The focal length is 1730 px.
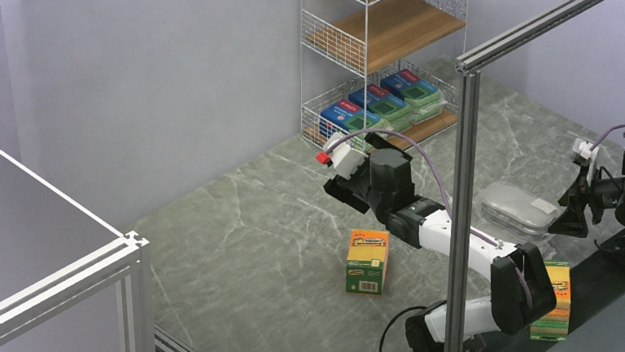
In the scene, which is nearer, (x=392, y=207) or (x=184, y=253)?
(x=392, y=207)

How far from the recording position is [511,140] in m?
3.76

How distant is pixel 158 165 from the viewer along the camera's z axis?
3.50m

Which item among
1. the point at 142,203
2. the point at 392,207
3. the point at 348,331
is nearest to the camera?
the point at 392,207

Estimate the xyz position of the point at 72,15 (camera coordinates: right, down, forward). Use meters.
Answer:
(-0.435, -0.290, 3.149)

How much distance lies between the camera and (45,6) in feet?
10.14

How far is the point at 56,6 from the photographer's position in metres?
3.11

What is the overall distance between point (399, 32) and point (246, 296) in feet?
2.28

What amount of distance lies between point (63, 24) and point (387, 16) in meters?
0.83

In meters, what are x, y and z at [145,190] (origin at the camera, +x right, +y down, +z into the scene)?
(-0.337, 0.029, 3.499)

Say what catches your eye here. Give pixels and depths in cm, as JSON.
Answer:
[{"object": "cleaning sponge pack", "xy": [365, 255], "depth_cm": 331.7}, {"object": "shelf", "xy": [422, 23], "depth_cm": 367.2}]

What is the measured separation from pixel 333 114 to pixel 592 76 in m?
0.58

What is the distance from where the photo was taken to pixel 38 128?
10.524 feet

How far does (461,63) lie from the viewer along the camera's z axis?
223.8 centimetres

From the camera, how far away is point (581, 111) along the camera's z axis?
385.6 cm

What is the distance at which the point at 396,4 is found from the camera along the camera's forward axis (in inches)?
147.08

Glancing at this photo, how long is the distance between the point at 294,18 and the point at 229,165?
338 mm

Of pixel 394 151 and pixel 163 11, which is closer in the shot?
pixel 394 151
